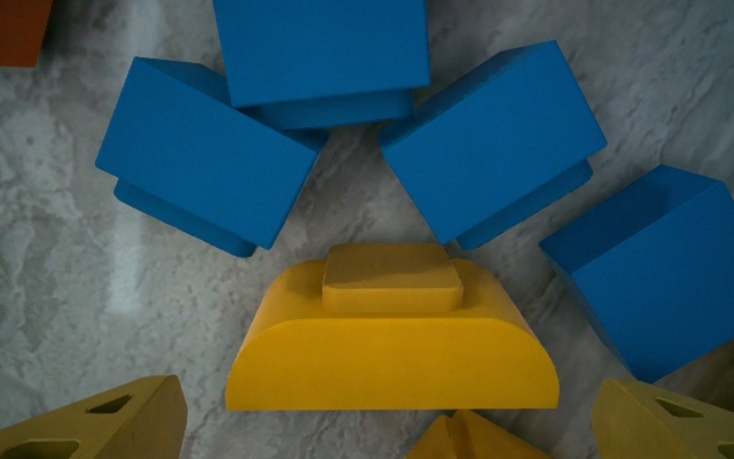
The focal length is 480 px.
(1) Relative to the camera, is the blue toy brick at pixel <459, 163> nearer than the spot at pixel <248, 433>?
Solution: Yes.
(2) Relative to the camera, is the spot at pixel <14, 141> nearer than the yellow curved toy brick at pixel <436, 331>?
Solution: No.
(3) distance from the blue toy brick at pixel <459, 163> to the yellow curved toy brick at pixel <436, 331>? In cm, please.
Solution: 3.1 centimetres.
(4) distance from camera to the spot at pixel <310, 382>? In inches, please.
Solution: 3.6 inches.
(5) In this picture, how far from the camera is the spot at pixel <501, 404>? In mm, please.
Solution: 93 millimetres.
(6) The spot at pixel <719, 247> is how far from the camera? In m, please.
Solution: 0.092 metres.
